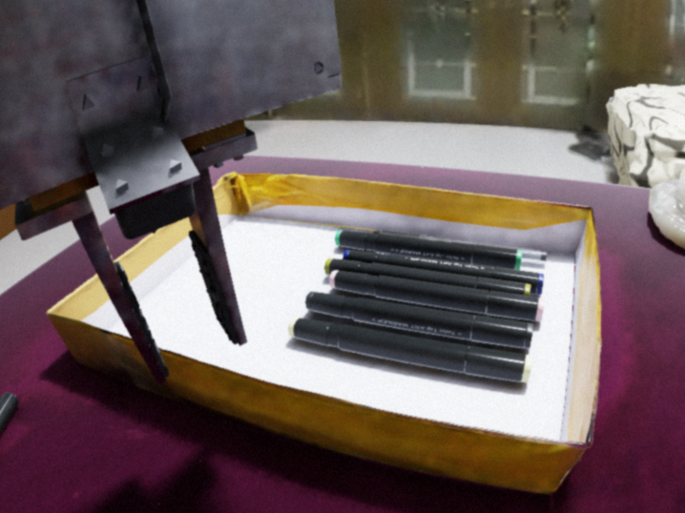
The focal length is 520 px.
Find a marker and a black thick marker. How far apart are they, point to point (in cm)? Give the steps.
Marker: pixel (363, 342), depth ≈ 29.9 cm
Black thick marker: pixel (463, 324), depth ≈ 30.6 cm
Difference across the image ≈ 6.1 cm
Depth difference = 30.6 - 29.9 = 0.7 cm
Distance = √(difference across the image² + depth difference²) = √(6.1² + 0.7²) = 6.1 cm
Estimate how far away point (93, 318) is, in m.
0.328
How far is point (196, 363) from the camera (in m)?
0.249
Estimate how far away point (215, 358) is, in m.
0.312
